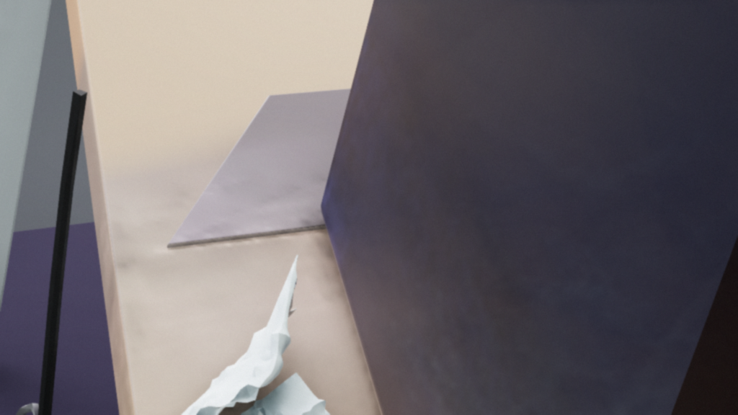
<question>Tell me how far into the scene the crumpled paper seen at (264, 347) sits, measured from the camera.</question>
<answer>0.928 meters</answer>
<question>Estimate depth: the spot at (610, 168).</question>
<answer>0.727 meters</answer>
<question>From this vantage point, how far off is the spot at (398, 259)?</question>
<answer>0.946 meters</answer>
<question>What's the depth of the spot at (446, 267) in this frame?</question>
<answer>0.882 meters</answer>
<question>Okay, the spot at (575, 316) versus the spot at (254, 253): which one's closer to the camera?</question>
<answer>The spot at (575, 316)</answer>
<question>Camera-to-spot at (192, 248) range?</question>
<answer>1.039 meters</answer>
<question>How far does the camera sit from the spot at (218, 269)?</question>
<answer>1.029 meters</answer>
